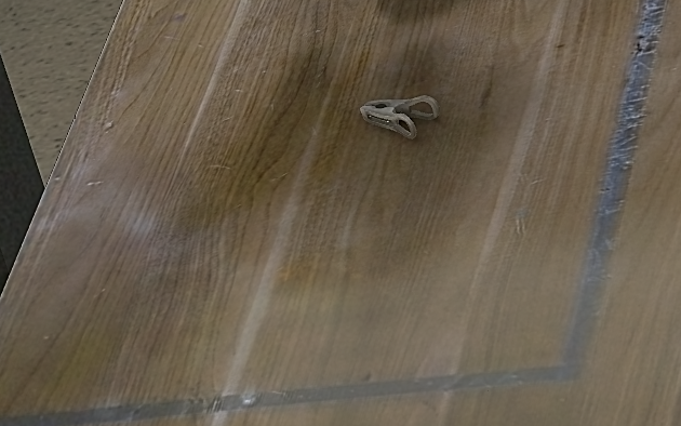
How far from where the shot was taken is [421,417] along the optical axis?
388.1 cm

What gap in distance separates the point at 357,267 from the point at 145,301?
167 millimetres

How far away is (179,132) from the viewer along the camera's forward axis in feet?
14.092

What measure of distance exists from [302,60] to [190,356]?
0.402 meters

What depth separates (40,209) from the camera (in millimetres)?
4250

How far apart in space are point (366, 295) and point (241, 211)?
0.183 m

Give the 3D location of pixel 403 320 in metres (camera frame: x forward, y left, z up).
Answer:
(3.992, -0.047, -0.080)

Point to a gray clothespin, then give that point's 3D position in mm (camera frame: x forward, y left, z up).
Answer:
(396,112), at (4218, -44, 78)

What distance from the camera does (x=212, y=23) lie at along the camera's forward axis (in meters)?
4.427

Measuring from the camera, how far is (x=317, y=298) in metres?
4.045

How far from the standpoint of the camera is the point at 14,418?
4011 millimetres

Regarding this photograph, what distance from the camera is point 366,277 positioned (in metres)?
4.052

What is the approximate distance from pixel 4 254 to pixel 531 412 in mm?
1073

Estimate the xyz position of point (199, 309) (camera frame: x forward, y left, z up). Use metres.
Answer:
(4.072, 0.107, -0.073)

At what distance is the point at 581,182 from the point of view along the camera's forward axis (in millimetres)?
4089
